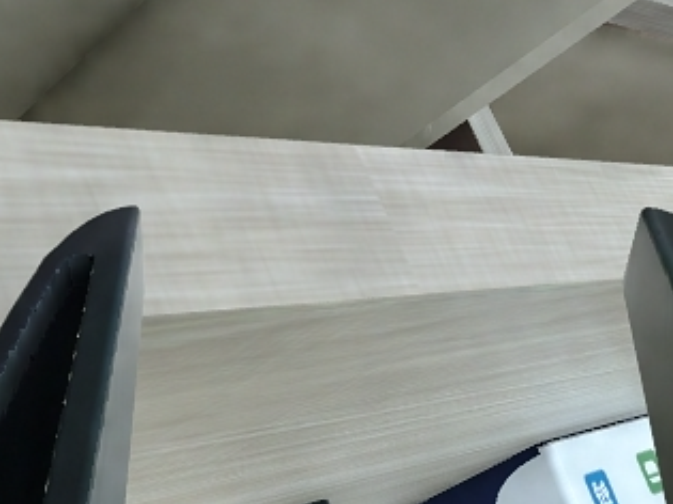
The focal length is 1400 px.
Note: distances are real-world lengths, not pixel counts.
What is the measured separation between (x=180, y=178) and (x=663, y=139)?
0.545m

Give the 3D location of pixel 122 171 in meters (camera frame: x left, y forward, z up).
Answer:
(0.030, 0.195, 0.011)

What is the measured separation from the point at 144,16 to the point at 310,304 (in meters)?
0.198

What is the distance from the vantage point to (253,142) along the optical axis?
0.222 meters

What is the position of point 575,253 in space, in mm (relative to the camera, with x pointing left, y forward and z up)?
(-49, 288, 0)

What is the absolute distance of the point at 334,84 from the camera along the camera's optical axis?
0.350m

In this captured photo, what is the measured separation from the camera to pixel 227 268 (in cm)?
20.2

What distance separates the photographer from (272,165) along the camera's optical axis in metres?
0.223

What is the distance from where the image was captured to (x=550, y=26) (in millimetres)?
313

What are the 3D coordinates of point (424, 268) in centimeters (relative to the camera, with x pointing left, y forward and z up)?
(-1.5, 24.1, -0.3)

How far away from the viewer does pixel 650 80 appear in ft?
2.013

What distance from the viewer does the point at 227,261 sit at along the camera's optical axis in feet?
0.664

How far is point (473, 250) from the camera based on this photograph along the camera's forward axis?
25.7 cm

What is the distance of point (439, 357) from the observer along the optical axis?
29.5cm
